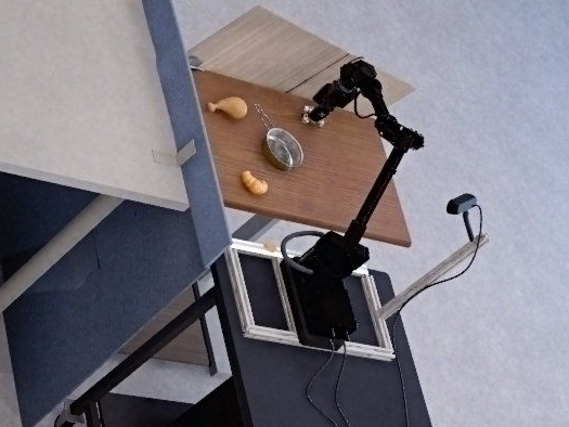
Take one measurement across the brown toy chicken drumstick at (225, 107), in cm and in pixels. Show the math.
Physical size ≈ 8.8 cm
Edge pixels: (207, 107), (246, 107)
Size in pixels = 246 − 207 = 39 px
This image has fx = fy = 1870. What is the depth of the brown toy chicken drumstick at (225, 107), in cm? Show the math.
Depth = focal length × physical size / size in pixels = 1870 × 8.8 / 39 = 421.9 cm
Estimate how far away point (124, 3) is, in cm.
393.7
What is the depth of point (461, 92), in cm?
608.7
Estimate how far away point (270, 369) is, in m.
3.769
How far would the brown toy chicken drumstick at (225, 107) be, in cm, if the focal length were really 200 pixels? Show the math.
Depth = focal length × physical size / size in pixels = 200 × 8.8 / 39 = 45.1 cm
